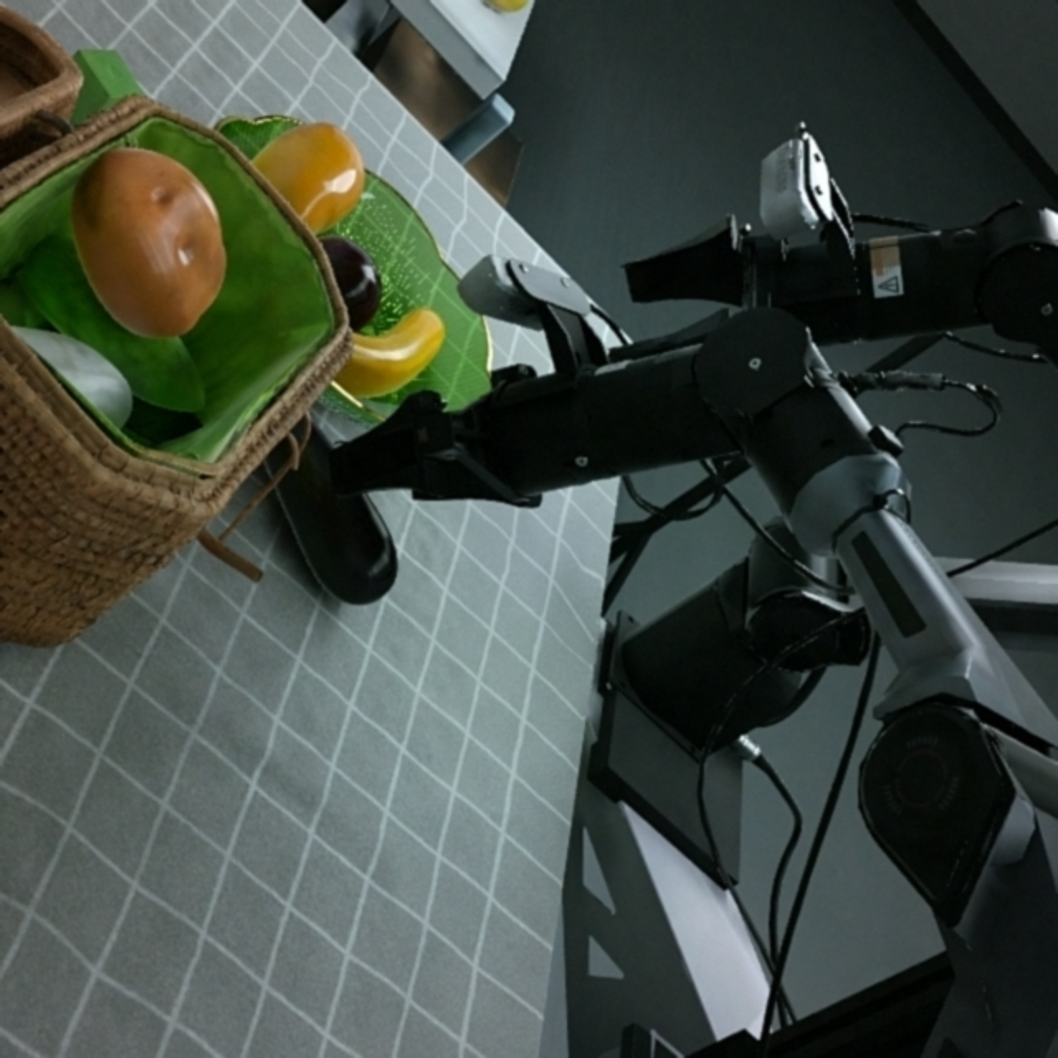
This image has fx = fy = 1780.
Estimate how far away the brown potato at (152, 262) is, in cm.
81.7
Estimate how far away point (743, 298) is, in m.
1.04
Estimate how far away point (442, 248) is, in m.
1.32
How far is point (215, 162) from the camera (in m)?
0.90
